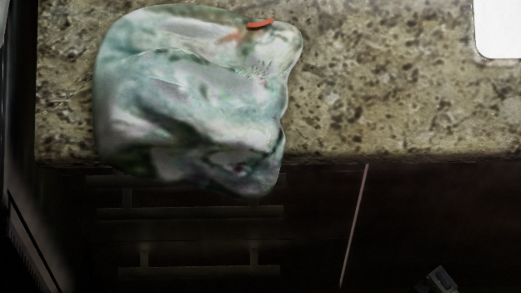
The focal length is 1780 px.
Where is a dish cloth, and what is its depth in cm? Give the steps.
Pixel: (212, 131)
Edge pixels: (92, 75), (284, 114)
Size in pixels = sqrt((284 - 92)**2 + (114 - 75)**2) = 196 px
Physical size ~ 17.6 cm
Depth = focal length * physical size / size in pixels = 1780 * 17.6 / 196 = 159.8 cm
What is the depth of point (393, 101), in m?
1.618
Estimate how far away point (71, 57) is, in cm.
161.9
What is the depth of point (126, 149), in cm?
157.8
